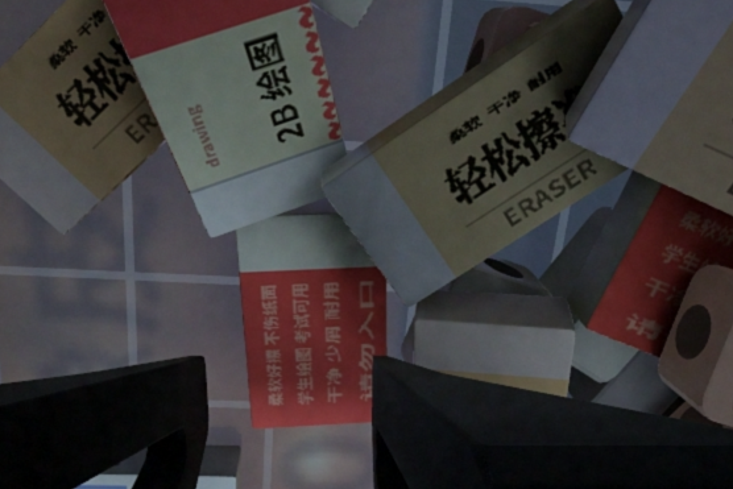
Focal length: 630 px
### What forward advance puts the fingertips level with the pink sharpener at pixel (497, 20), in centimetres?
0.7 cm

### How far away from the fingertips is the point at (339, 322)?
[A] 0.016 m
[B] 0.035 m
A

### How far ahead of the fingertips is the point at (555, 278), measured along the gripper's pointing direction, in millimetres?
18 mm

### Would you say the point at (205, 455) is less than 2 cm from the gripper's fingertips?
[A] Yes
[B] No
B

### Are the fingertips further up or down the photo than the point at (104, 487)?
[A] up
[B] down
A

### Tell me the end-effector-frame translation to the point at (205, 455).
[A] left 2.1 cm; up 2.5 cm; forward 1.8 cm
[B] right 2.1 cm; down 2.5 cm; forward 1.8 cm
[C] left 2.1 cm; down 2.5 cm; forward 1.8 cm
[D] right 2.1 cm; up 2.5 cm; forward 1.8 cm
C

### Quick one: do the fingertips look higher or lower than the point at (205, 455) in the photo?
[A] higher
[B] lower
A

